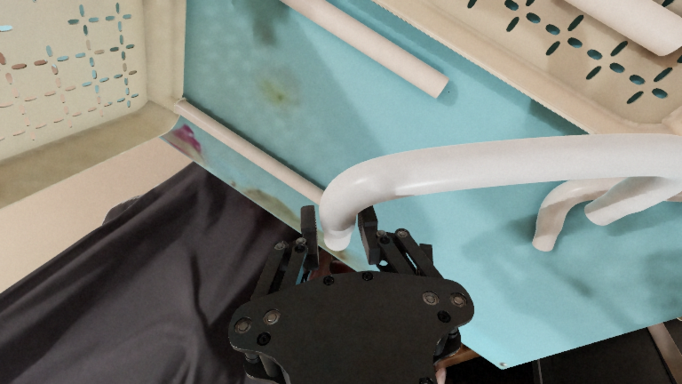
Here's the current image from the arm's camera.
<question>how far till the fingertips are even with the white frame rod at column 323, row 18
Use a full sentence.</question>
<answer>The remaining forward travel before the fingers are even with the white frame rod at column 323, row 18 is 0.156 m.</answer>
